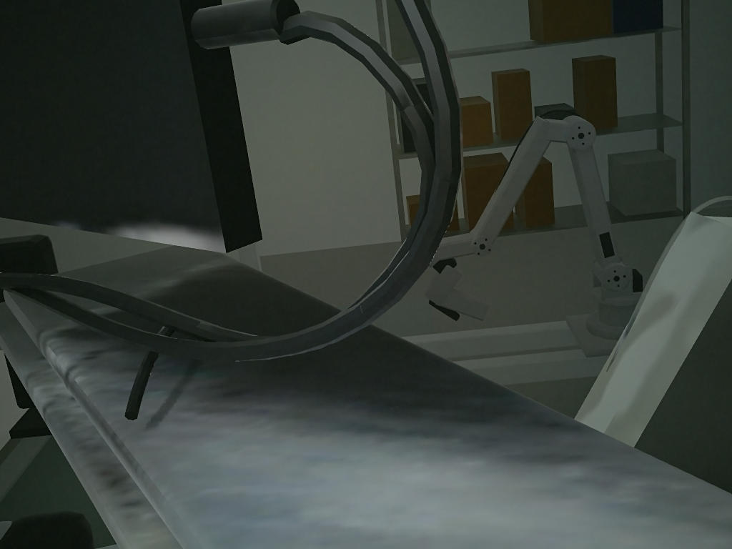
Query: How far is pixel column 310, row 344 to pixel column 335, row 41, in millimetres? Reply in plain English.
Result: 68 millimetres or so.
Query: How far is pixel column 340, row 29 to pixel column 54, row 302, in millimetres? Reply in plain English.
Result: 154 millimetres or so.
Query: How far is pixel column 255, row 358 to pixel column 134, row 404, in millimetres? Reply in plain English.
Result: 61 millimetres or so.
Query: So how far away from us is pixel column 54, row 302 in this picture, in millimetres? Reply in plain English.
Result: Somewhere near 276 millimetres.
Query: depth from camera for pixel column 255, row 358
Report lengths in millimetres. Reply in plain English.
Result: I'd say 213 millimetres.
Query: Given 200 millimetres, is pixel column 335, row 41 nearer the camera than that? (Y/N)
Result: Y
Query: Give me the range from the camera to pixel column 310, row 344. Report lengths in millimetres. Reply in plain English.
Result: 197 millimetres, roughly.
